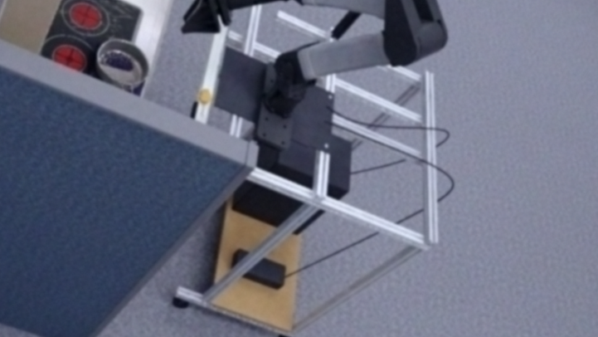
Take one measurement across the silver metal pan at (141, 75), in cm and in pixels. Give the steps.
Real size: about 9.8 cm
Edges: (97, 54), (148, 75)
Apparent size = sqrt((148 - 97)^2 + (75 - 54)^2) = 55 px
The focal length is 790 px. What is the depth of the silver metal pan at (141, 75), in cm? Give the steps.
Distance from the camera = focal length * real size / apparent size = 790 * 9.8 / 55 = 140.8 cm
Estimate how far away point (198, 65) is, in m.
2.45
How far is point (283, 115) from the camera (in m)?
1.53
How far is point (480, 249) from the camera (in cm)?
253.4
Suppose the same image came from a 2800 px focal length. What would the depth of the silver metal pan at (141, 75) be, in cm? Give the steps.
Distance from the camera = focal length * real size / apparent size = 2800 * 9.8 / 55 = 498.9 cm
